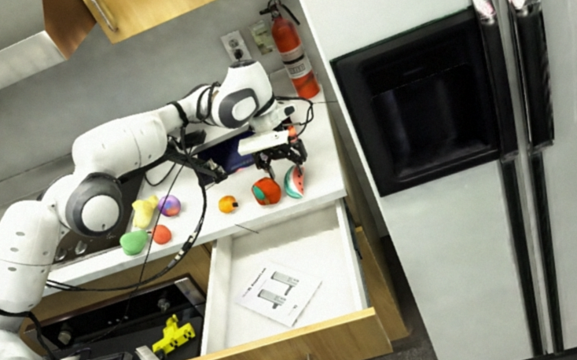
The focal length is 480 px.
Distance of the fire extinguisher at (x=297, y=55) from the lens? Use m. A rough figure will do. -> 1.6
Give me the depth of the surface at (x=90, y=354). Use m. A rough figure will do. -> 1.4
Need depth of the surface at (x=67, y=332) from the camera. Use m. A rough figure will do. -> 1.6
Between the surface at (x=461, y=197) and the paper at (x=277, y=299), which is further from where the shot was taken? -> paper at (x=277, y=299)
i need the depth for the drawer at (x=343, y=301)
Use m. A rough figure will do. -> 1.2
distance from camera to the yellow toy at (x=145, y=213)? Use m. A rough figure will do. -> 1.5
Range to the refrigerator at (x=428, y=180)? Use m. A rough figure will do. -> 1.1
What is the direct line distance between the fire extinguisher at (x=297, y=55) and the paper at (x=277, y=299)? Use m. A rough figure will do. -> 0.8
